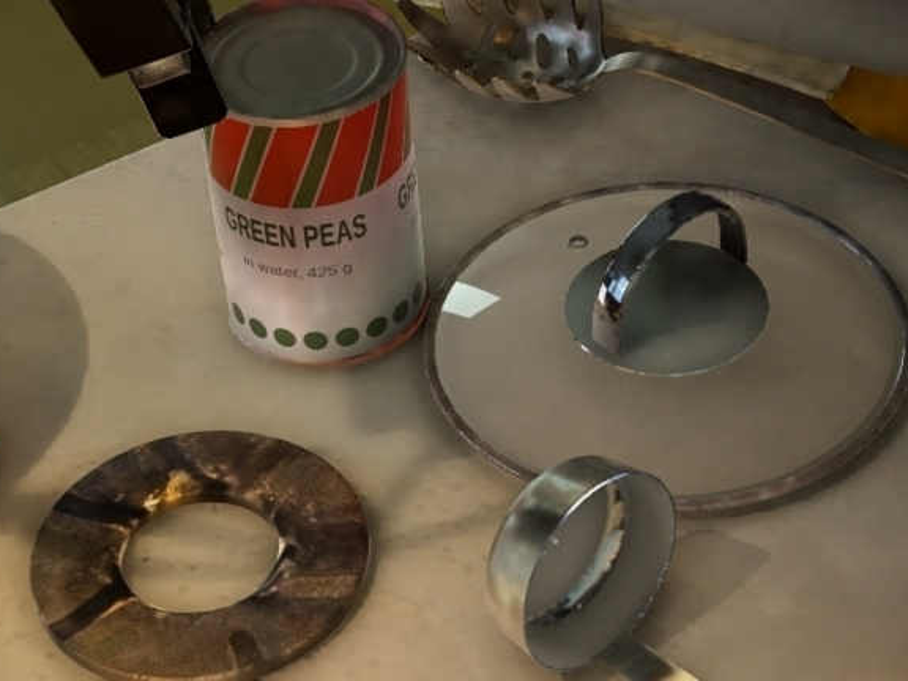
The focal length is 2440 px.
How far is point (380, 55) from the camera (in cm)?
83.2
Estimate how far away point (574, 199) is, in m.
0.926
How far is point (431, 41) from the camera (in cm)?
100.3
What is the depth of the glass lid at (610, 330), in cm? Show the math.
True size ≈ 17.2 cm
Edge pixels: (435, 295), (905, 390)
Size in the image = √((905 − 435)² + (390 − 295)²) = 480 px
Depth = focal length × true size / size in the image = 2440 × 17.2 / 480 = 87.4 cm
